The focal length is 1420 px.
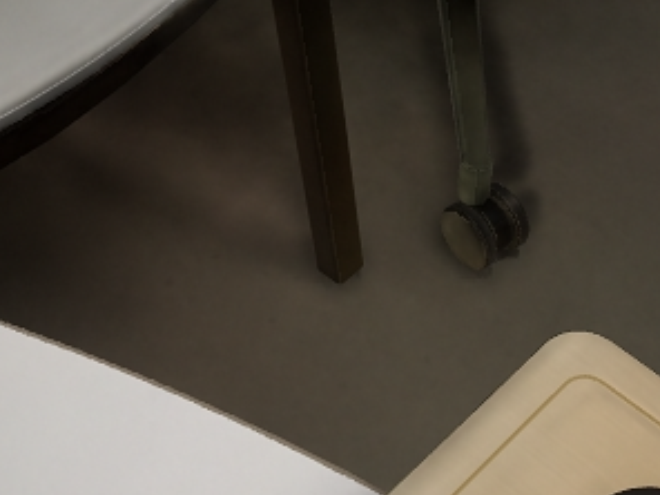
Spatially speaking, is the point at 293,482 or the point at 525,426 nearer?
the point at 525,426

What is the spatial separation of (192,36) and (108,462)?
45.20 inches

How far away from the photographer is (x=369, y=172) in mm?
1235

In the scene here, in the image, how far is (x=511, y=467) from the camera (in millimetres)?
188

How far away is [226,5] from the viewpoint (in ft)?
4.490

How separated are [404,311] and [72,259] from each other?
27.8 centimetres

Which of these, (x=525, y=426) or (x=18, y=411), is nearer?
(x=525, y=426)

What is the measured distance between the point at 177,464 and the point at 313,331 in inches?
35.87

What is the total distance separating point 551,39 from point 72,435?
116.6cm

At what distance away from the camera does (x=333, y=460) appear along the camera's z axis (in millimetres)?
1059

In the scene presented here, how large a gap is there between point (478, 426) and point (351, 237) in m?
0.940

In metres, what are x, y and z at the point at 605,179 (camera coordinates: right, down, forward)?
(0.240, -0.059, 1.230)

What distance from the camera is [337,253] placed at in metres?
1.129

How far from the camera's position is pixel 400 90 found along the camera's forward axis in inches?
51.09

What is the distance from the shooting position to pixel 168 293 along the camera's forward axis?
3.790ft

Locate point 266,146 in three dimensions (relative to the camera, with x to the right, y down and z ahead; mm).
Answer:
(-56, -90, 1255)

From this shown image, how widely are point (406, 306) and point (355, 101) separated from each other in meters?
0.234

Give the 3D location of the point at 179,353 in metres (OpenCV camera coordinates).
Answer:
(-0.118, 0.083, 1.119)

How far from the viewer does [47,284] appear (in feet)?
3.810

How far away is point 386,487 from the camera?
1045mm
